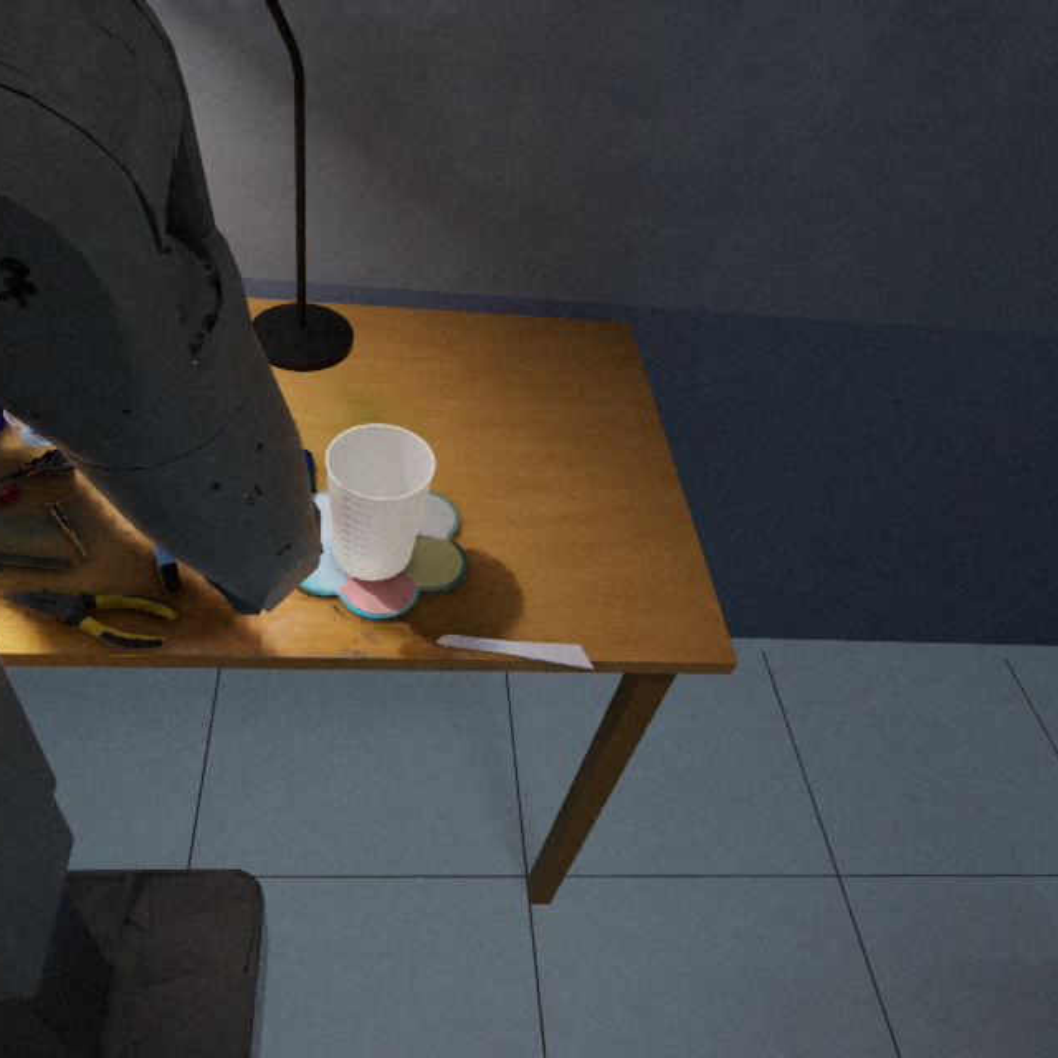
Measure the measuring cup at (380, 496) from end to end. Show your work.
Physical span ≈ 16.2 cm
Edge pixels: (380, 423), (380, 580)
Apparent span = 580 − 423 = 157 px
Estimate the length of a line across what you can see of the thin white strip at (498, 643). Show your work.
Physical span ≈ 14.7 cm
Edge pixels: (443, 635), (586, 657)
Apparent span = √((586 − 443)² + (657 − 635)²) = 145 px
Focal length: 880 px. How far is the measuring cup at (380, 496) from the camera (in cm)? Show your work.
Distance from the camera = focal length × physical span ÷ apparent span = 880 × 16.2 ÷ 157 = 90.8 cm
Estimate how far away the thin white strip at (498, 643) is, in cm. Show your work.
Distance from the camera = focal length × physical span ÷ apparent span = 880 × 14.7 ÷ 145 = 89.2 cm
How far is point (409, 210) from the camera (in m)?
1.181
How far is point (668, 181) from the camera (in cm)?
116.9
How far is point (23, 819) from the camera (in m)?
0.719
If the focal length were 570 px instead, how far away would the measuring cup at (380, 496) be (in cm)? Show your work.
Distance from the camera = focal length × physical span ÷ apparent span = 570 × 16.2 ÷ 157 = 58.8 cm
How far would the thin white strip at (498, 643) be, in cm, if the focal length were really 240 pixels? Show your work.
Distance from the camera = focal length × physical span ÷ apparent span = 240 × 14.7 ÷ 145 = 24.3 cm
